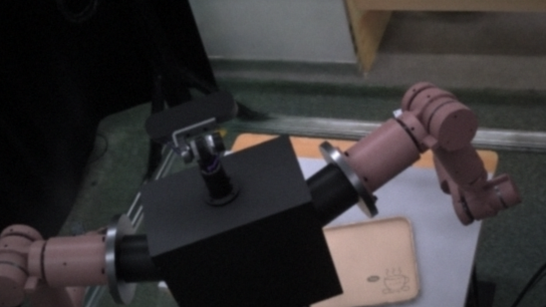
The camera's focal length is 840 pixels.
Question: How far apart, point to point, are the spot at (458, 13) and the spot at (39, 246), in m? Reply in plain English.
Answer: Best guess: 2.63 meters.

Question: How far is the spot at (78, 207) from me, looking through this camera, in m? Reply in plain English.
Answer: It's about 3.47 meters away.

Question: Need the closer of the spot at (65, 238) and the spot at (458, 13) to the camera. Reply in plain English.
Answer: The spot at (65, 238) is nearer.

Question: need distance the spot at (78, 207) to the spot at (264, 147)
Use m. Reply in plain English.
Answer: About 2.10 meters, straight-line.

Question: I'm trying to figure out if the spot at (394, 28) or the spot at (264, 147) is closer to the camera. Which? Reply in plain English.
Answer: Closer: the spot at (264, 147)

